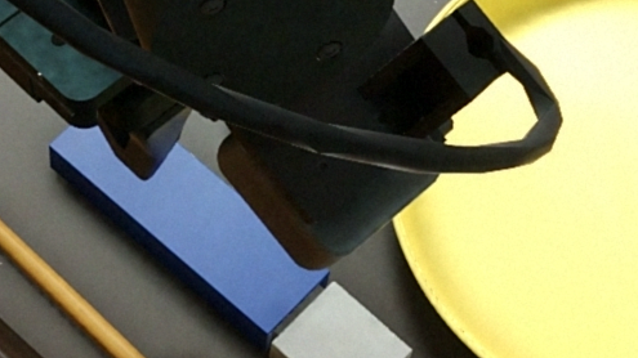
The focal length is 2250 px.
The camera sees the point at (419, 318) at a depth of 72.8 centimeters.
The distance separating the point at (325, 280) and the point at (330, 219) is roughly 17.2 centimeters.
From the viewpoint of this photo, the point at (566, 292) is 73.2 centimeters away.
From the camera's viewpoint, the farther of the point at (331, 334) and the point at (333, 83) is the point at (331, 334).
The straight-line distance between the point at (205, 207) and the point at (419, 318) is 7.8 centimeters.
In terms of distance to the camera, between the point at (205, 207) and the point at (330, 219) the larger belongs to the point at (205, 207).
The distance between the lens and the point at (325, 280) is 71.8 centimeters.
